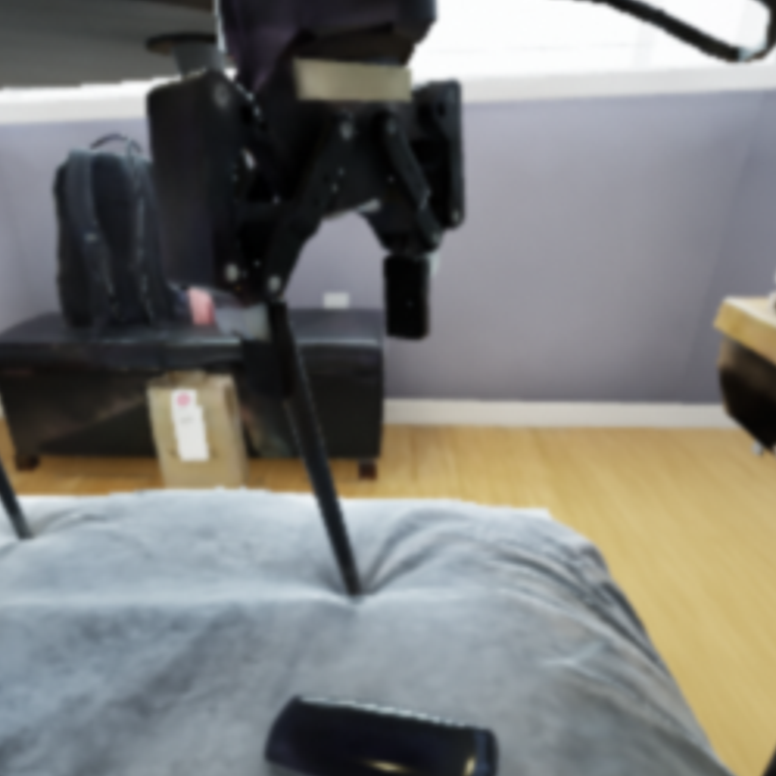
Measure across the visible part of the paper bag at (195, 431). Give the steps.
True size ≈ 25.4 cm
Endpoints: (154, 439), (242, 423)
Apparent size = √((242 − 154)² + (439 − 423)²) = 89 px
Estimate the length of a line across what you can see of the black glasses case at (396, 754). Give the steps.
True size ≈ 15.8 cm
Endpoints: (269, 729), (498, 774)
Apparent size = √((498 − 269)² + (774 − 729)²) = 233 px
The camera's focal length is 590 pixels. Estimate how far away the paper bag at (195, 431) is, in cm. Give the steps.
Distance = focal length × true size / apparent size = 590 × 25.4 / 89 = 168.4 cm
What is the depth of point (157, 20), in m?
0.347
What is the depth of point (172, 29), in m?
0.369
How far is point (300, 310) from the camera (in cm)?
200.9
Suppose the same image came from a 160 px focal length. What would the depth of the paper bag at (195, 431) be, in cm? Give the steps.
Distance = focal length × true size / apparent size = 160 × 25.4 / 89 = 45.7 cm
